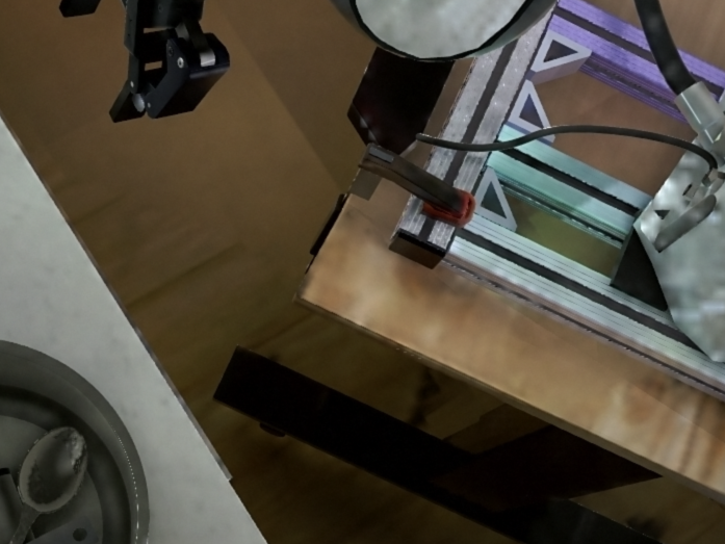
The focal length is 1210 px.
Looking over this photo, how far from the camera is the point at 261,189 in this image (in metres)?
1.695

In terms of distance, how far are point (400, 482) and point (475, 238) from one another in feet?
2.367

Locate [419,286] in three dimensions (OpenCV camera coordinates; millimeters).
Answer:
(43, 11, 916)

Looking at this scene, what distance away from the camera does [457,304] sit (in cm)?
91.8

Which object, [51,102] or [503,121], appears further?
[51,102]

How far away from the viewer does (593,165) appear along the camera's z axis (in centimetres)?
96.9

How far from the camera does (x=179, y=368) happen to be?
1606 mm

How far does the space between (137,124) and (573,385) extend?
0.945 metres

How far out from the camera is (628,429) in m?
0.919

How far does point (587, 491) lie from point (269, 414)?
480 mm

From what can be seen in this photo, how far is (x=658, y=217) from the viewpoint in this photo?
0.913 metres

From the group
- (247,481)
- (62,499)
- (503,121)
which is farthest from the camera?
(247,481)

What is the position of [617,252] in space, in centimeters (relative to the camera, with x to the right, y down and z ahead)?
(19.9, -1.5, 95.4)

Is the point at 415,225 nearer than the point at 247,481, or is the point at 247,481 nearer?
the point at 415,225

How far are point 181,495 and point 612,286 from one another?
387 mm

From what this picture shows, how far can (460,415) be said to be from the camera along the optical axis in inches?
65.61

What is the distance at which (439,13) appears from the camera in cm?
47.2
